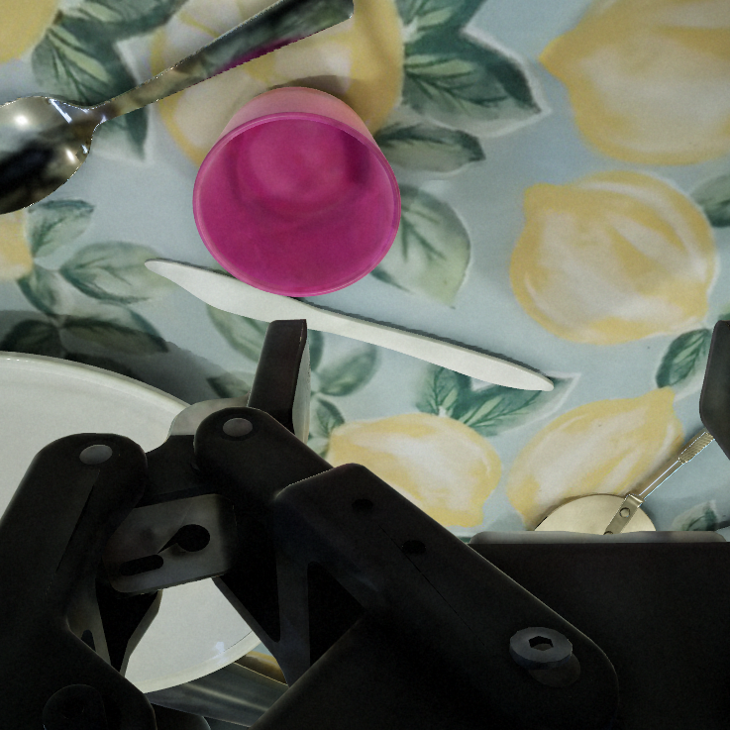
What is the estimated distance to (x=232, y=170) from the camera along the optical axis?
0.267 metres

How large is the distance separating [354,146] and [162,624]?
0.843ft

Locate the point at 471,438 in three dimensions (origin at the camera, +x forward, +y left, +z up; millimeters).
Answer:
(355, -45, -31)

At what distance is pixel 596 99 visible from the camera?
10.26 inches

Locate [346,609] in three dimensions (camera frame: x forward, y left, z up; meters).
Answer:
(0.105, 0.002, -0.030)

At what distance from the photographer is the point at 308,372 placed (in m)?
0.151

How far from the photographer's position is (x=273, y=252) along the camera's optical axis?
0.269m

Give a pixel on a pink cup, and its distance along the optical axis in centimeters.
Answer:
(334, 209), 27.8 centimeters

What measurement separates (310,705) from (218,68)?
0.204 m

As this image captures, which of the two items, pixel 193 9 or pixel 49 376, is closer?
pixel 193 9

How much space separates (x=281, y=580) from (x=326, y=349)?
217 mm

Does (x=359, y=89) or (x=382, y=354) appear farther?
(x=382, y=354)

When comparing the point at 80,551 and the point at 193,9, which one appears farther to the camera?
the point at 193,9

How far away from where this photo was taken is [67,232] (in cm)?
28.2

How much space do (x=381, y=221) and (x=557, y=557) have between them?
0.171 m

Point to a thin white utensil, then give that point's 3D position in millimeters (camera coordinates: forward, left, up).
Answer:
(231, 294), at (299, 47, 25)

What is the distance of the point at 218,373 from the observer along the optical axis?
0.325 meters

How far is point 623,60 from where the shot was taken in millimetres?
252

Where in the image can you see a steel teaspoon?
(36,152)

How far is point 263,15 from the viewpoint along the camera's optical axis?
0.236 metres
